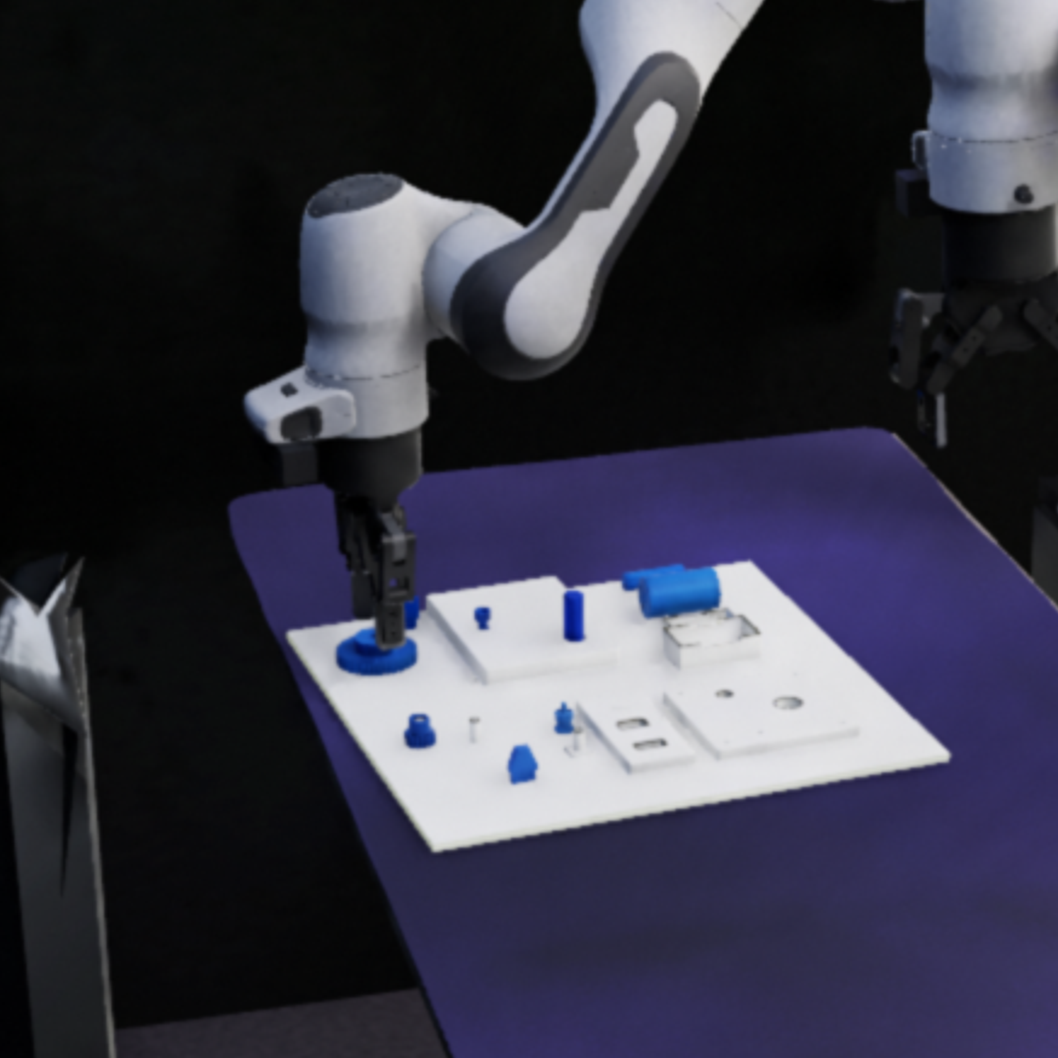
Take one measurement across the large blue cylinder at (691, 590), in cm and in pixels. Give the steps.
Physical span ≈ 6.4 cm
Opposite edges: (639, 598), (721, 587)
Span in pixels = √((721 − 639)² + (598 − 587)²) = 83 px
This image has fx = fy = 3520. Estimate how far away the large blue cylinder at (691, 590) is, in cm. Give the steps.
Depth = focal length × physical span / span in pixels = 3520 × 6.4 / 83 = 271.4 cm
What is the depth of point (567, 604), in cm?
264.2
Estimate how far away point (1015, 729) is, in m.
2.547
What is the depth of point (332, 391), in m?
2.532
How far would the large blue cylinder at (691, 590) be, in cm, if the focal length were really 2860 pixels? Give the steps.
Depth = focal length × physical span / span in pixels = 2860 × 6.4 / 83 = 220.5 cm
